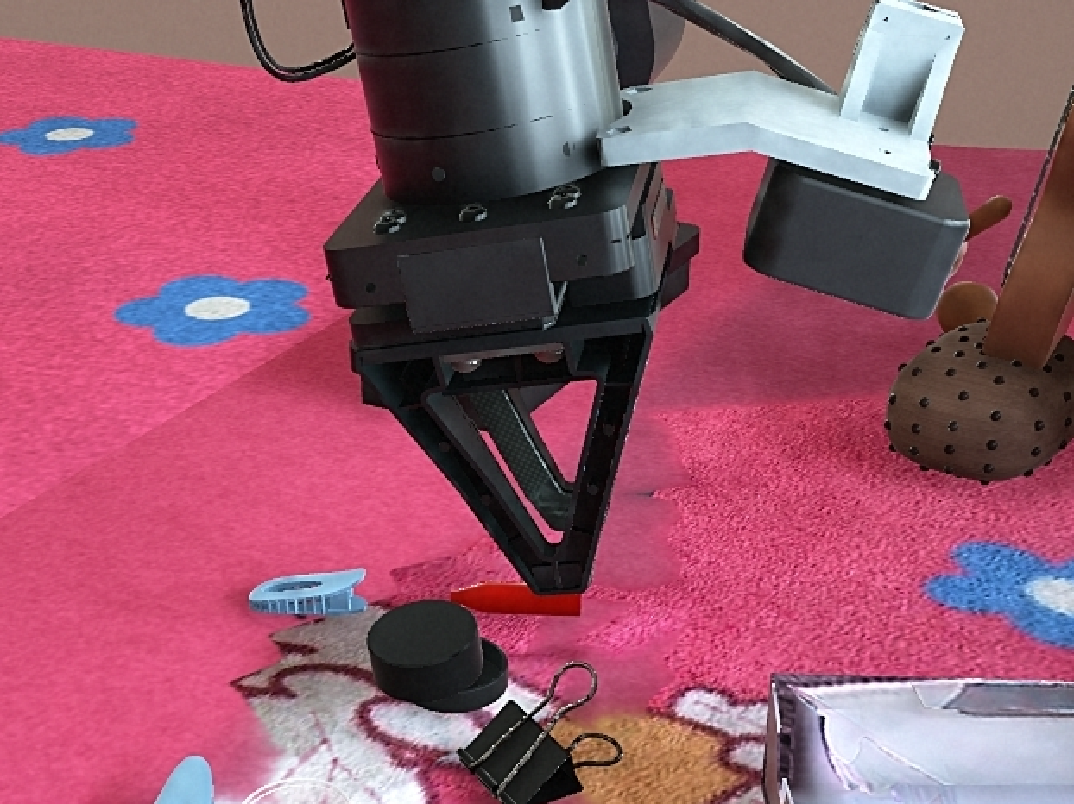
<question>For a two-finger grasp, how wide is the black disc at 410,649? (Unit: centimeters) Return JSON.</question>
<answer>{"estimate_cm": 3}</answer>
<question>Work out how far the black disc at 410,649 is from the camera's viewpoint. (Unit: centimeters) Return JSON.</question>
<answer>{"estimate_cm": 46}</answer>
<question>Let me know the depth of the blue hair clip at 337,587. (Unit: centimeters) Return JSON.</question>
<answer>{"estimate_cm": 51}</answer>
